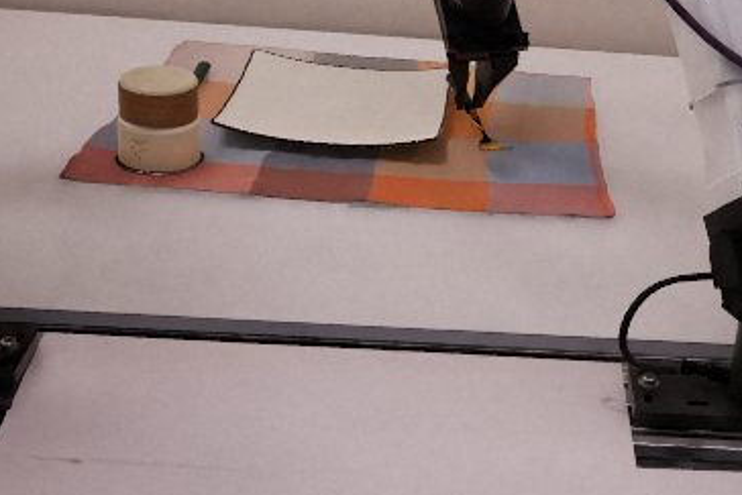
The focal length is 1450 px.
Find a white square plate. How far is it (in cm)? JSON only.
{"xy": [329, 115], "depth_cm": 145.7}
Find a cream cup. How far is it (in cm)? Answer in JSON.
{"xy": [160, 145], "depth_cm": 128.9}
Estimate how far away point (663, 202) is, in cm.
135.8
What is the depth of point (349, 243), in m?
1.218
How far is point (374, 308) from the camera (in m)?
1.119
